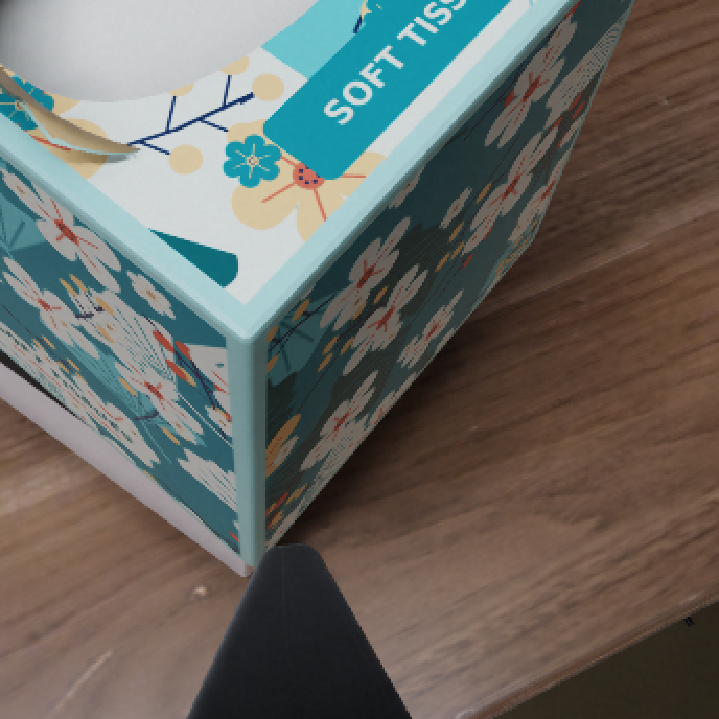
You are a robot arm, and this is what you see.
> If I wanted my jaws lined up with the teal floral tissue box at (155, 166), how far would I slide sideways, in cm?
Maybe 1.7 cm to the left.
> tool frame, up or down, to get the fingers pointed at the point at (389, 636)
Move down.
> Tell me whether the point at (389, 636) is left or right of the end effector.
Should be right.
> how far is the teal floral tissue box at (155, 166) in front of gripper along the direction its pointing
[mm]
71 mm more.
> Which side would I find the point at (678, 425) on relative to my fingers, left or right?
The answer is right.
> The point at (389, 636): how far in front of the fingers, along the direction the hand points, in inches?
About 6.7 in, forward only.
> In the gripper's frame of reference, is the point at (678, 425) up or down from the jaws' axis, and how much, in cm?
Move 14.6 cm down.
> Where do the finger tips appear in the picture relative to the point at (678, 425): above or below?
The finger tips appear below the point at (678, 425) in the picture.
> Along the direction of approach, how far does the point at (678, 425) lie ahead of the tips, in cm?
About 22.1 cm.
